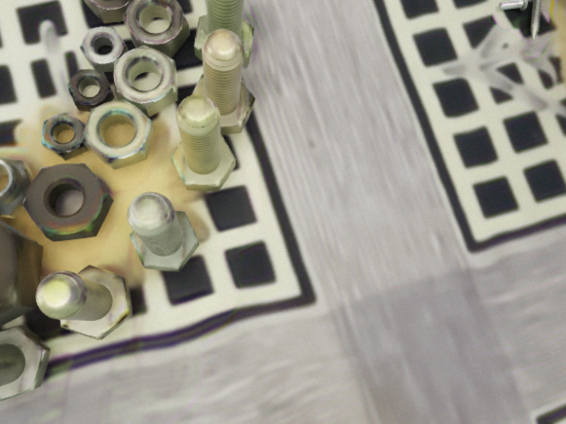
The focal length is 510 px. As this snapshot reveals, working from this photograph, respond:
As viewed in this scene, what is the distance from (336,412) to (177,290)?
6.3 centimetres

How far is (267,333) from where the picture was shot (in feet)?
0.529

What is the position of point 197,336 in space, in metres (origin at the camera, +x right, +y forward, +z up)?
(-0.027, 0.159, -0.039)

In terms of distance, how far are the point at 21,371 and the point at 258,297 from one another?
0.070m

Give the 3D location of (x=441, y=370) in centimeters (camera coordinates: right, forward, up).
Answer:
(5.2, 16.6, -5.1)

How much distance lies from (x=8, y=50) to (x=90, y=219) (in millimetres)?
67

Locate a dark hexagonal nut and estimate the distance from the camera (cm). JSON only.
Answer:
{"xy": [65, 173], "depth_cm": 15.3}

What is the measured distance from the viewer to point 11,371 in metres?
0.133

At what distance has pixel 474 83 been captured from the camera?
18.9 centimetres

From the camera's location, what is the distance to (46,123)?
0.159m

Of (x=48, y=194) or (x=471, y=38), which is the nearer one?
(x=48, y=194)

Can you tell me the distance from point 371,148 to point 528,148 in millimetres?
59

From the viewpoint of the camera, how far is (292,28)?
7.21 inches

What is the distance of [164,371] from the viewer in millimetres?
155

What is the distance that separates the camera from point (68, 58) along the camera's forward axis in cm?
17.1

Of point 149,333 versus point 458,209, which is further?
point 458,209

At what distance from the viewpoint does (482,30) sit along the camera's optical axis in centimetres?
19.3
